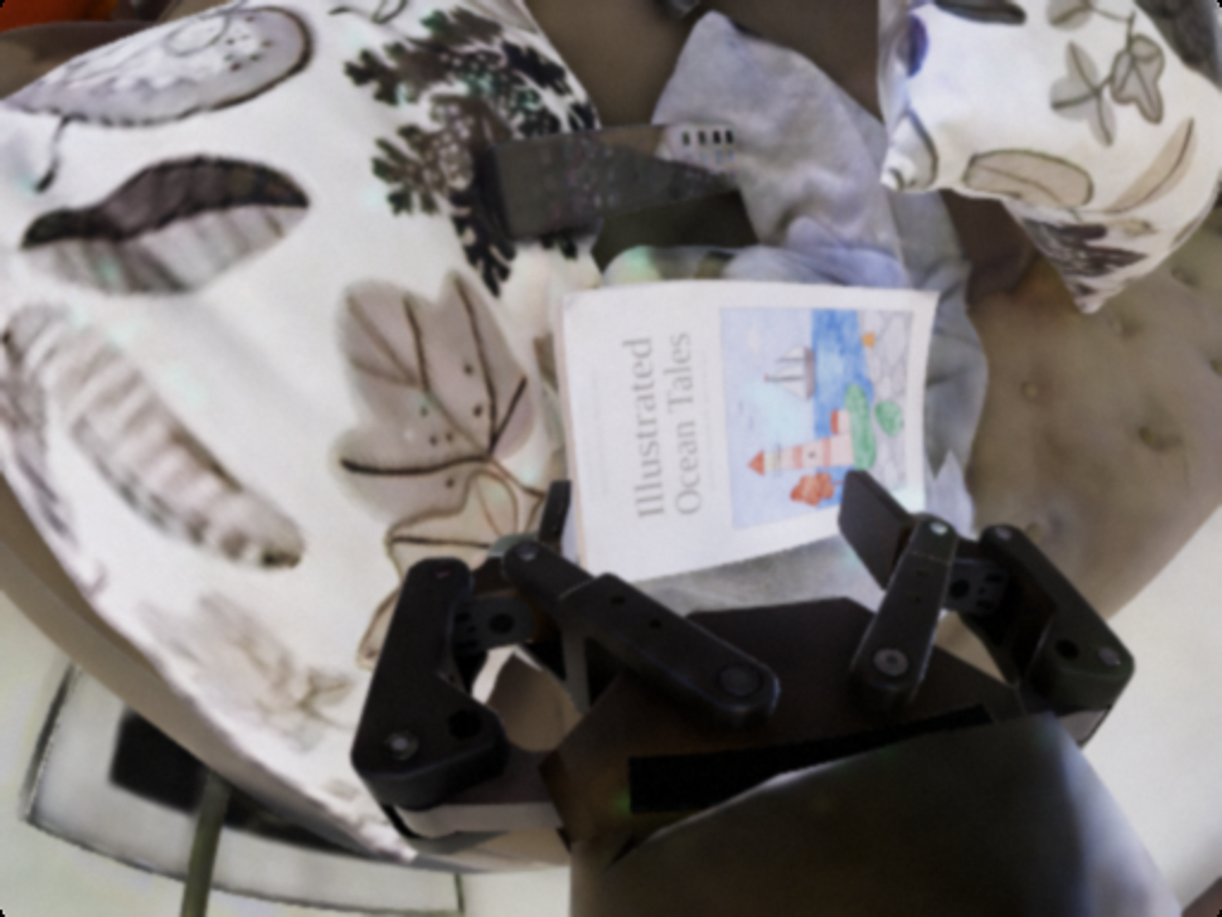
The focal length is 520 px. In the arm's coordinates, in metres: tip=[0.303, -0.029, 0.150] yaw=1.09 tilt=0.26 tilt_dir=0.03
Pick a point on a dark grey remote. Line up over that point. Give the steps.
Dark grey remote: pixel (595, 177)
Going straight down, the gripper lands at: (664, 394)
Offset right in the picture: about -0.017 m
Offset up in the picture: about 0.084 m
Picture right, in the arm's axes = (cos(yaw), sin(yaw)) = (cos(1.09), sin(1.09)) = (0.462, 0.887)
Picture up, in the arm's axes = (-sin(yaw), cos(yaw)) = (-0.887, 0.462)
Move = offset right * picture right + offset up * picture up = -0.017 * (0.462, 0.887) + 0.084 * (-0.887, 0.462) = (-0.082, 0.024) m
New position = tip + move = (0.303, -0.029) + (-0.082, 0.024) = (0.221, -0.005) m
Distance to move = sqrt((-0.082)^2 + 0.024^2) = 0.085 m
Lined up already (within 0.02 m)? 0.085 >= 0.02, so no
